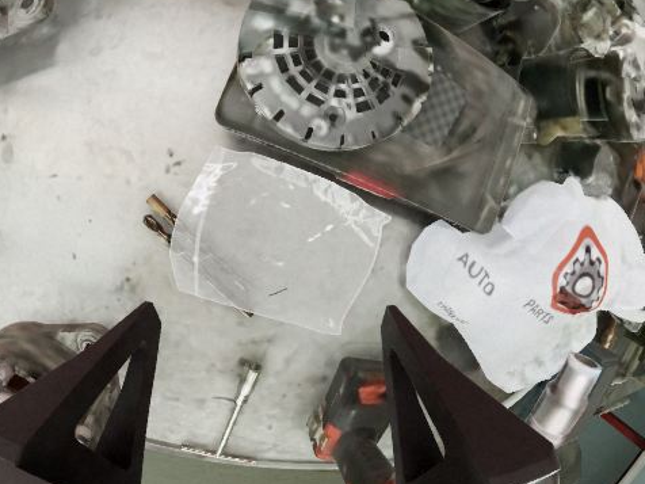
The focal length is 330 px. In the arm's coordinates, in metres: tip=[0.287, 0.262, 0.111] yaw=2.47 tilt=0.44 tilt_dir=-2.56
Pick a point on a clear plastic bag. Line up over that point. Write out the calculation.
Clear plastic bag: at (266, 218)
Where the gripper would land: (257, 236)
Error right in the picture ≈ 0.006 m
Error up in the picture ≈ 0.013 m
Picture right, in the arm's axes = (cos(yaw), sin(yaw)) = (cos(2.47), sin(2.47)) = (-0.783, 0.622)
Picture up, in the arm's axes = (-sin(yaw), cos(yaw)) = (-0.622, -0.783)
Move = error right × picture right + error up × picture up = 0.006 × (-0.783, 0.622) + 0.013 × (-0.622, -0.783) = (-0.013, -0.006) m
New position = tip + move = (0.287, 0.262) + (-0.013, -0.006) = (0.274, 0.256) m
Distance to move = √((-0.013)² + (-0.006)²) = 0.014 m
Lined up before the move (within 0.02 m)? 0.014 < 0.02, so yes
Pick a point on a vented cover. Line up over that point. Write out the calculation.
Vented cover: at (350, 30)
Where the gripper would land: (257, 236)
Error right in the picture ≈ 0.046 m
Error up in the picture ≈ 0.124 m
Picture right, in the arm's axes = (cos(yaw), sin(yaw)) = (cos(2.47), sin(2.47)) = (-0.783, 0.622)
Picture up, in the arm's axes = (-sin(yaw), cos(yaw)) = (-0.622, -0.783)
Move = error right × picture right + error up × picture up = 0.046 × (-0.783, 0.622) + 0.124 × (-0.622, -0.783) = (-0.113, -0.068) m
New position = tip + move = (0.287, 0.262) + (-0.113, -0.068) = (0.174, 0.194) m
Distance to move = √((-0.113)² + (-0.068)²) = 0.132 m
Lined up before the move (within 0.02 m)? 0.132 ≥ 0.02, so no
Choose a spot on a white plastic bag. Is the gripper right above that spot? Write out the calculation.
White plastic bag: at (525, 303)
Where the gripper would land: (257, 236)
Error right in the picture ≈ 0.195 m
Error up in the picture ≈ -0.044 m
Picture right, in the arm's axes = (cos(yaw), sin(yaw)) = (cos(2.47), sin(2.47)) = (-0.783, 0.622)
Picture up, in the arm's axes = (-sin(yaw), cos(yaw)) = (-0.622, -0.783)
Move = error right × picture right + error up × picture up = 0.195 × (-0.783, 0.622) + (-0.044) × (-0.622, -0.783) = (-0.125, 0.156) m
New position = tip + move = (0.287, 0.262) + (-0.125, 0.156) = (0.162, 0.418) m
Distance to move = √((-0.125)² + 0.156²) = 0.200 m
Lined up (within 0.02 m)? 0.200 ≥ 0.02, so no
